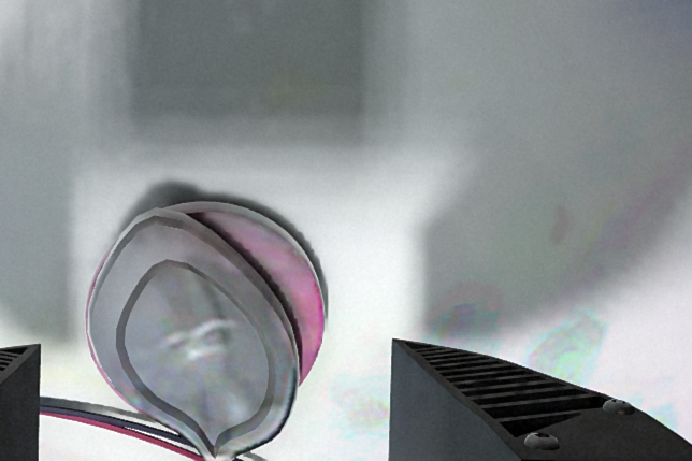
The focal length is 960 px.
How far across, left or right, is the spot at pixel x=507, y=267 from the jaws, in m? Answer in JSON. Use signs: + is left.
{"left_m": -0.062}
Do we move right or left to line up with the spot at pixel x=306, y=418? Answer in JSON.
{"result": "right"}
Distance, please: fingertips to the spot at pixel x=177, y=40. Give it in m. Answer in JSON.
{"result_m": 0.070}
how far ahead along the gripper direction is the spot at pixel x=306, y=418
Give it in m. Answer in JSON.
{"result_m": 0.037}
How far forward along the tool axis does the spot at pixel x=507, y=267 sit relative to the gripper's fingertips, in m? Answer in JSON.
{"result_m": 0.028}
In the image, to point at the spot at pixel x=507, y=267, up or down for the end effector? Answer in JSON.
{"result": "up"}
